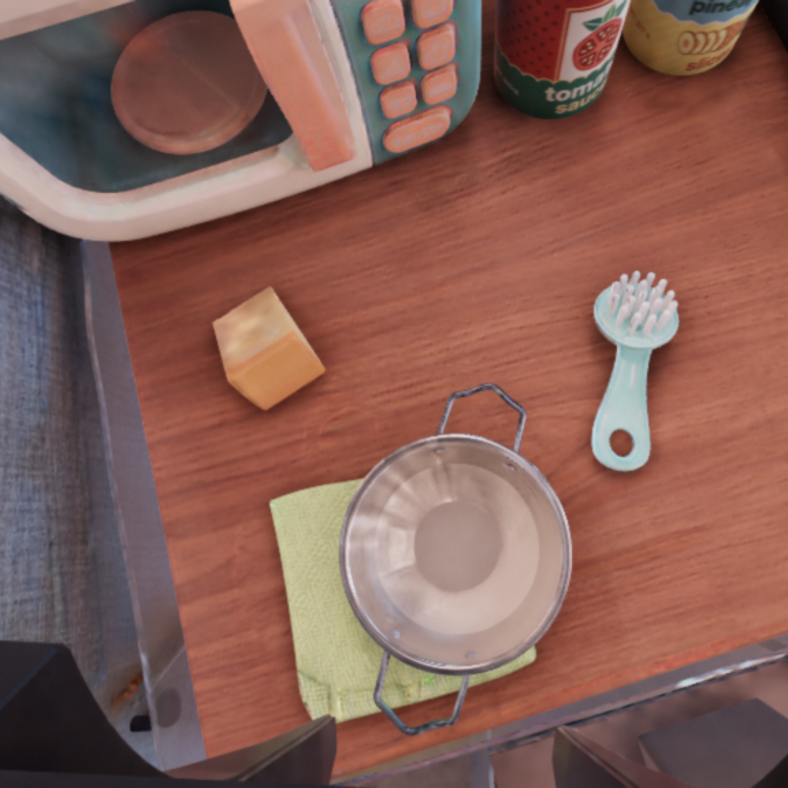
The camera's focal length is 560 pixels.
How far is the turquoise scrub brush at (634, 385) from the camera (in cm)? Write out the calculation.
True size ~ 9.6 cm
Edge pixels: (634, 469), (636, 271)
Size in pixels = sqrt((636 - 634)**2 + (469 - 271)**2) = 198 px
Distance = focal length * true size / size in pixels = 560 * 9.6 / 198 = 27.2 cm
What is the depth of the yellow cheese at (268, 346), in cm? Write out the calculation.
True size ~ 4.1 cm
Edge pixels: (225, 375), (298, 328)
Size in pixels = sqrt((298 - 225)**2 + (375 - 328)**2) = 87 px
Distance = focal length * true size / size in pixels = 560 * 4.1 / 87 = 26.4 cm
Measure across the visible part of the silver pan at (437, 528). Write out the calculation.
True size ~ 9.8 cm
Edge pixels: (367, 474), (535, 642)
Size in pixels = sqrt((535 - 367)**2 + (642 - 474)**2) = 238 px
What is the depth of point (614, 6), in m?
0.25
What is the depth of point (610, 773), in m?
0.10
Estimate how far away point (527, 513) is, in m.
0.26
